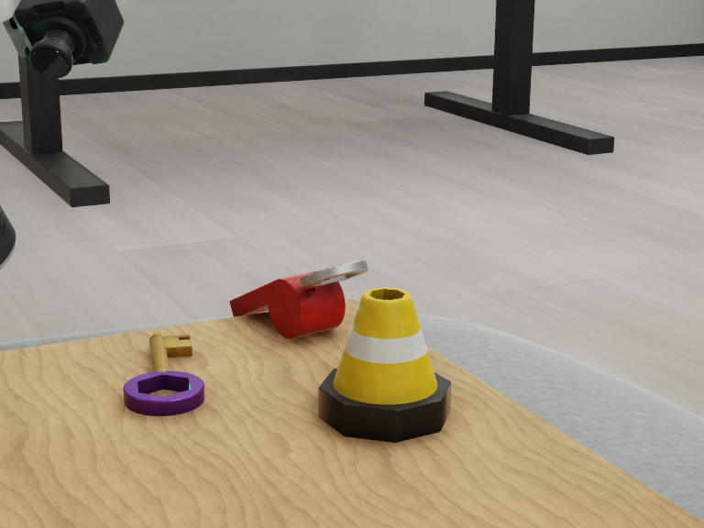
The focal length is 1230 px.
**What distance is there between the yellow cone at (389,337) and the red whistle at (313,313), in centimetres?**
6.9 centimetres

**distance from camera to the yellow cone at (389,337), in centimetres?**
31.4 centimetres

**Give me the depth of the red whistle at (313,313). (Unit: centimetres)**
37.9 centimetres

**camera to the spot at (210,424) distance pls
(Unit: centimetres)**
32.3 centimetres

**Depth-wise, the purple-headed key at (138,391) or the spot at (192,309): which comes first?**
the purple-headed key at (138,391)

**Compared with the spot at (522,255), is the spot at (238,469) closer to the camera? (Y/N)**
Y

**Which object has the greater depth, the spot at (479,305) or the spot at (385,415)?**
the spot at (479,305)

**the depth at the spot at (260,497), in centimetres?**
28.4 centimetres

